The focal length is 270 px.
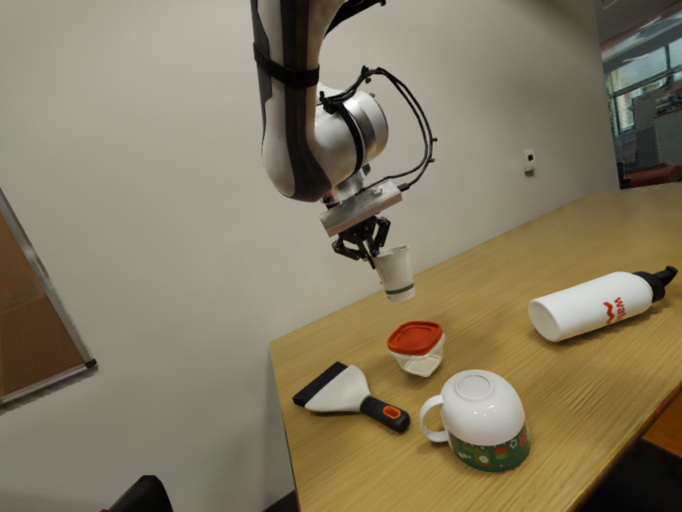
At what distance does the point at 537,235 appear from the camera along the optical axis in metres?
1.188

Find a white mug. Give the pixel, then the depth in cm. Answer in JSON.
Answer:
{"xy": [478, 438], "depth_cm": 33.7}

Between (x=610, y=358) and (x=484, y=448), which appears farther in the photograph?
(x=610, y=358)

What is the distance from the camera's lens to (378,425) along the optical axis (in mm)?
489

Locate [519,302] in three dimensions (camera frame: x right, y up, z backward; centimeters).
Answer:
(50.7, -13.0, -70.9)

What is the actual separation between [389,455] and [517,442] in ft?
0.637

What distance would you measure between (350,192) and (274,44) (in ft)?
0.825

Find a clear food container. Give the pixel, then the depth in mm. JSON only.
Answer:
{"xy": [426, 364], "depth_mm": 538}

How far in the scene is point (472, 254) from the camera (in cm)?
125.6

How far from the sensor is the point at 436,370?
1.869 feet

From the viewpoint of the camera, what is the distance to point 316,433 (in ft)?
1.734

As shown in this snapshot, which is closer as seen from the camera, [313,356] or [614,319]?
[614,319]

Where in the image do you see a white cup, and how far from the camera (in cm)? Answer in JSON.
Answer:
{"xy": [393, 263], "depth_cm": 54.0}

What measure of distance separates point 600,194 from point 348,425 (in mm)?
2013

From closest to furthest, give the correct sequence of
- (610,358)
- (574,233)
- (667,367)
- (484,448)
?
(484,448) < (667,367) < (610,358) < (574,233)

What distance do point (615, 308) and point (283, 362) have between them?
33.15 inches

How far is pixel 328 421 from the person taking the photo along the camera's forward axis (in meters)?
0.547

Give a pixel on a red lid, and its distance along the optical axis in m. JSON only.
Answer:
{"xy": [412, 332], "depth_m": 0.605}

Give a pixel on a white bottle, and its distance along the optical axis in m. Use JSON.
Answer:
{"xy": [590, 306], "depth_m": 0.478}

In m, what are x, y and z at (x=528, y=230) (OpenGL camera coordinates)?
(0.998, 0.137, -1.319)

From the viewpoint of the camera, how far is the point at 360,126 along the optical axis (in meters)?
0.331

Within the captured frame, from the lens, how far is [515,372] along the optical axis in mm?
485
